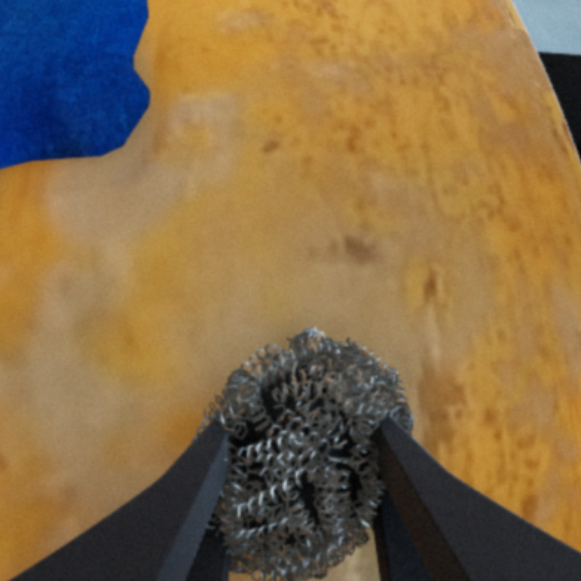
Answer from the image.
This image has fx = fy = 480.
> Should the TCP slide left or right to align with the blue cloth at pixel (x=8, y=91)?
left
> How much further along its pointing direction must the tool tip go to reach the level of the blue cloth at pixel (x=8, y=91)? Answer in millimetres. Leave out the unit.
90
